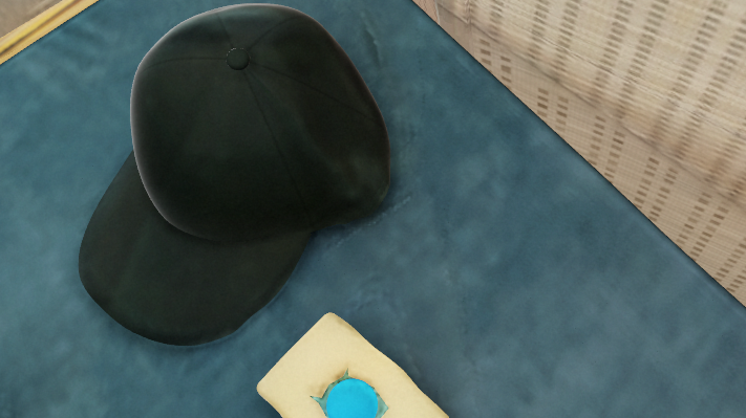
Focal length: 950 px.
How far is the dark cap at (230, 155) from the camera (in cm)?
69.2
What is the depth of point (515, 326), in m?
0.68
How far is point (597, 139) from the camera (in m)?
0.95
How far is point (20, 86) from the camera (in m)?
0.78
